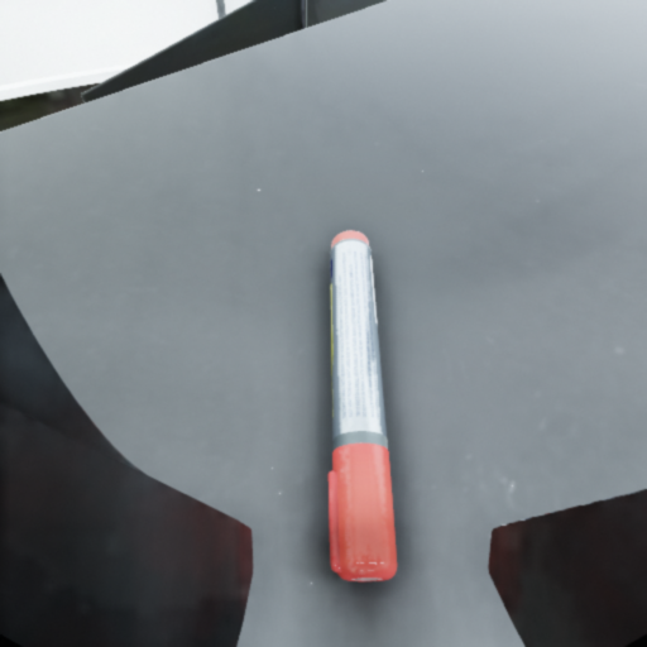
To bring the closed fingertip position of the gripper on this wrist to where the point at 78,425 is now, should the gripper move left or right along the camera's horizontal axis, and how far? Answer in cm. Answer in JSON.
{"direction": "left", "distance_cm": 3.1}

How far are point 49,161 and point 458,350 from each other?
22.6 centimetres

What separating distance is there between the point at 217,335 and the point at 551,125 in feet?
0.780

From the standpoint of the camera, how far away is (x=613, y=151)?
0.258m

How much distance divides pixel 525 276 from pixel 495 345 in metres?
0.043

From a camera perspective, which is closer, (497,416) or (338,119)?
(497,416)

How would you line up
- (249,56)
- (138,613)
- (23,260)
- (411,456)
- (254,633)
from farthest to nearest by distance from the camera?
1. (249,56)
2. (23,260)
3. (411,456)
4. (254,633)
5. (138,613)

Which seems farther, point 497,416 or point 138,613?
point 497,416

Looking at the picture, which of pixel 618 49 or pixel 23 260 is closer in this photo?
pixel 23 260

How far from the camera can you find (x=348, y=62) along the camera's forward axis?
0.306 m

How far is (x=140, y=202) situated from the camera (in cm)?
21.9

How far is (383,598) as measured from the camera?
0.422 feet

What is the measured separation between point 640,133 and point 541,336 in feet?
0.590

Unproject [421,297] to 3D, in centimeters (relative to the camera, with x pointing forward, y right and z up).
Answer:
(19.2, 4.2, 1.1)

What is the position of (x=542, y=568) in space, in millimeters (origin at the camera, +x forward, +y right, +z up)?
(80, 39, -44)

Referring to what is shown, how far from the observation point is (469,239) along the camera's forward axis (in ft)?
0.698

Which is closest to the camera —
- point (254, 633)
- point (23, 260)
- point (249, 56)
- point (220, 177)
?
point (254, 633)

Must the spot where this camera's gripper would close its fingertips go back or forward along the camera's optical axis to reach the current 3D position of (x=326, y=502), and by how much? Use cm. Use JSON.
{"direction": "forward", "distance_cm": 3.9}

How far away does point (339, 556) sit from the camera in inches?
4.81

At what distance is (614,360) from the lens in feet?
0.581

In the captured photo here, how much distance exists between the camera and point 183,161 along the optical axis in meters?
0.239

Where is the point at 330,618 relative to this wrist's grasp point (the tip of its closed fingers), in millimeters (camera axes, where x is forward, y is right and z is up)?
(21, -9, -31)

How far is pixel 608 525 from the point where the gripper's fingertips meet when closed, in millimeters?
56

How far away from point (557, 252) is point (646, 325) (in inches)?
1.90

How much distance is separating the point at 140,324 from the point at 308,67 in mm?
220

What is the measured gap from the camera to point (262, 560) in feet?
0.436

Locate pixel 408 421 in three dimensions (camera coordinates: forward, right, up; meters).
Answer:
(0.160, 0.030, -0.035)
